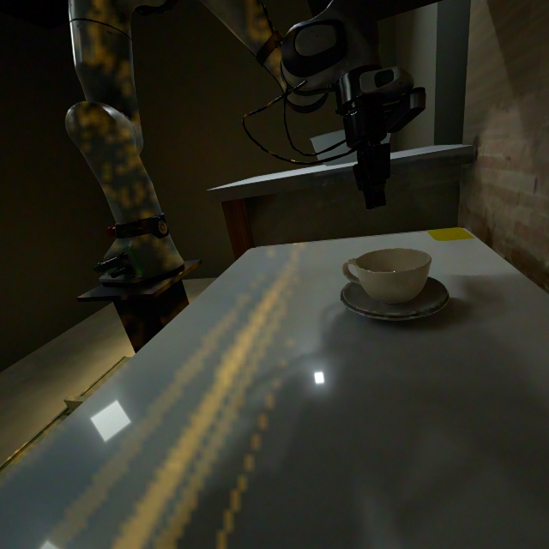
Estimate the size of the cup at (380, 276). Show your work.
Physical size: about 12.5 cm
Edge pixels: (345, 276), (427, 276)
Size in pixels = 427 - 345 = 82 px
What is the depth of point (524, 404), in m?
0.25
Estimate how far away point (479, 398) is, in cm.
26.6
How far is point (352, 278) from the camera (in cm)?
46.8
